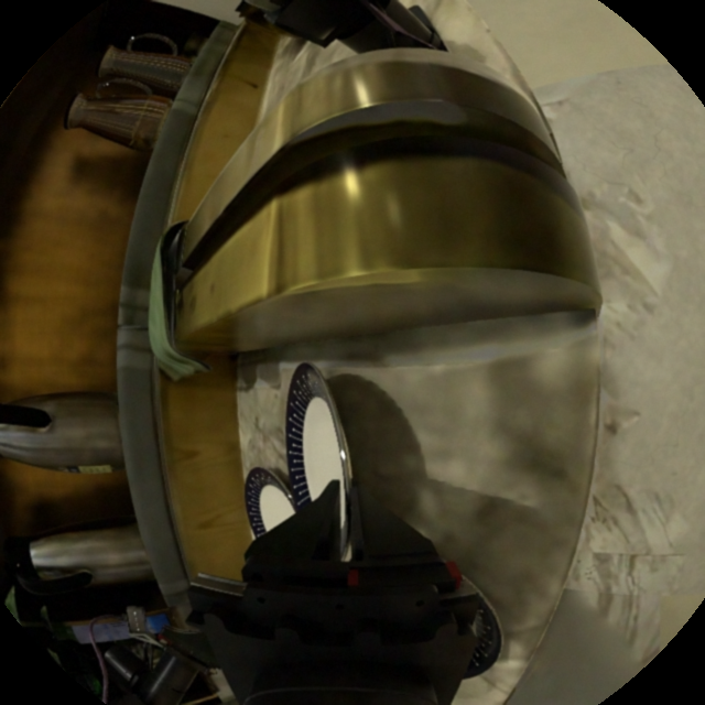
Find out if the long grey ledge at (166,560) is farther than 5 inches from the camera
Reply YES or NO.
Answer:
YES
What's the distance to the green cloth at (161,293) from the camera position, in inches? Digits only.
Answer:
8.8
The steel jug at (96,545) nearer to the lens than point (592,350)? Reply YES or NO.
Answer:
NO
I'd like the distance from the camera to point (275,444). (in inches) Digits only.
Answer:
12.6
